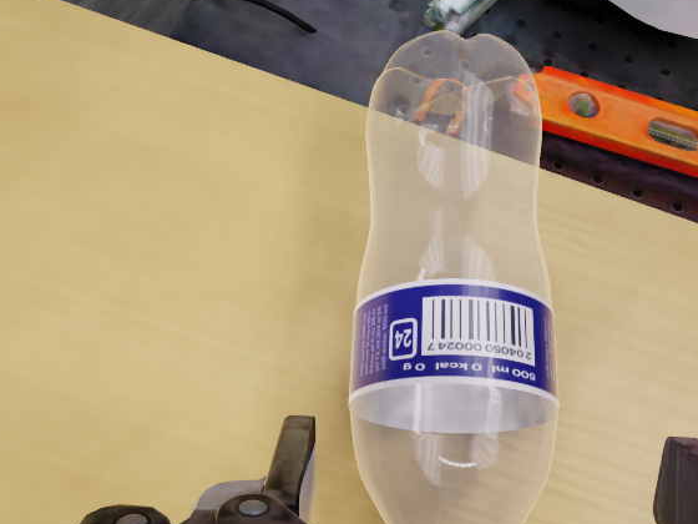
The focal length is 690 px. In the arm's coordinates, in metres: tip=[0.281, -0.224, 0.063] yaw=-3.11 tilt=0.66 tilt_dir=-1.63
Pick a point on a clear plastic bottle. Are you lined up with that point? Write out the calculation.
Clear plastic bottle: pixel (456, 349)
Spot straight below the gripper: (464, 451)
Offset right in the image ~ -0.003 m
Offset up in the image ~ 0.027 m
Image right, in the arm's axes = (cos(yaw), sin(yaw)) = (cos(-3.11), sin(-3.11)) = (-1.000, -0.032)
Image up, in the arm's axes = (-sin(yaw), cos(yaw)) = (0.032, -1.000)
Move = offset right * image right + offset up * image up = -0.003 * (-1.000, -0.032) + 0.027 * (0.032, -1.000) = (0.004, -0.027) m
New position = tip + move = (0.281, -0.224) + (0.004, -0.027) = (0.285, -0.251) m
Length of the move = sqrt(0.004**2 + (-0.027)**2) = 0.027 m
Lined up (within 0.02 m)? 0.027 >= 0.02, so no
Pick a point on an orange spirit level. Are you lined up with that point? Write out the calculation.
Orange spirit level: pixel (573, 101)
Spot straight below the gripper: (464, 451)
Offset right in the image ~ 0.101 m
Offset up in the image ~ 0.240 m
Image right, in the arm's axes = (cos(yaw), sin(yaw)) = (cos(-3.11), sin(-3.11)) = (-1.000, -0.032)
Image up, in the arm's axes = (-sin(yaw), cos(yaw)) = (0.032, -1.000)
Move = offset right * image right + offset up * image up = 0.101 * (-1.000, -0.032) + 0.240 * (0.032, -1.000) = (-0.093, -0.243) m
New position = tip + move = (0.281, -0.224) + (-0.093, -0.243) = (0.188, -0.467) m
Length of the move = sqrt((-0.093)**2 + (-0.243)**2) = 0.260 m
Lined up (within 0.02 m)? 0.260 >= 0.02, so no
